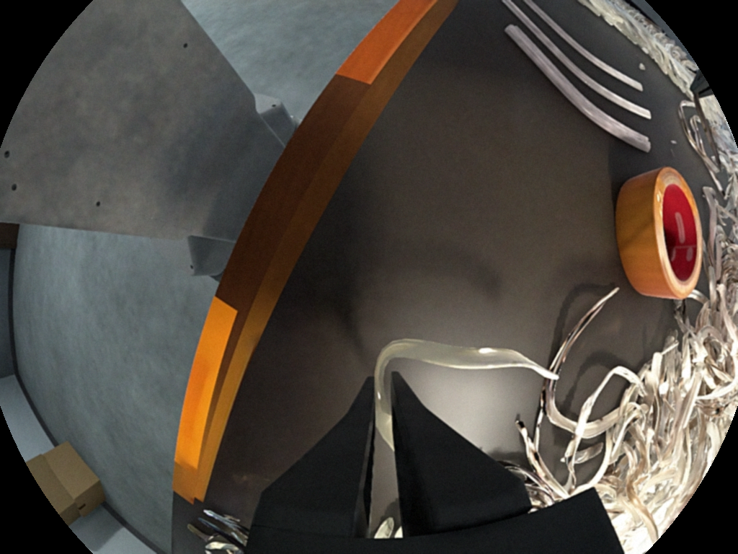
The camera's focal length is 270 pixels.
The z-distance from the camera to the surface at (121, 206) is 0.15 m.
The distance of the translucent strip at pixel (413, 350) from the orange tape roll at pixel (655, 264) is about 0.18 m.
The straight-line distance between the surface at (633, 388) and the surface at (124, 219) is 0.46 m.
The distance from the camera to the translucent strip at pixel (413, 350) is 0.10 m.
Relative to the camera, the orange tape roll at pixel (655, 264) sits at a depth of 0.11 m.
